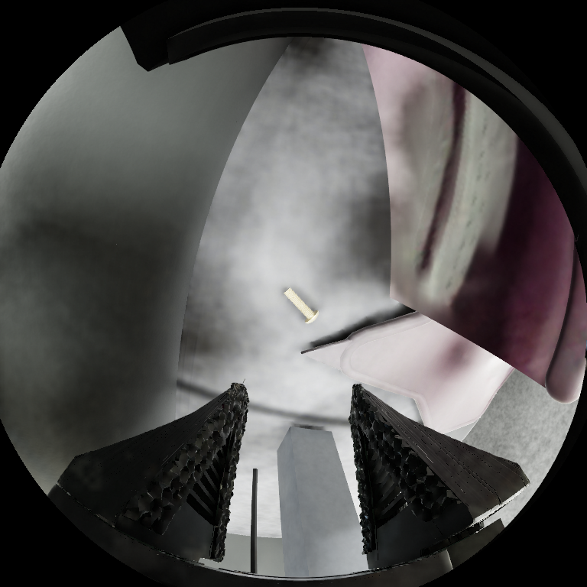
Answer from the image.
**How far is the screw located at x=306, y=309 from where the picture was taken (centimetres)? Leave out the unit.**
14.7

**How far is point x=89, y=364 from where the picture was taken (centimetres)? Leave out the unit.**
5.3

**How far is point x=402, y=336 from where the picture was taken (centimetres)? Leave out the unit.**
14.6

**How far is point x=391, y=256 from where the picture was taken (centimetres)? Leave out the unit.**
15.0

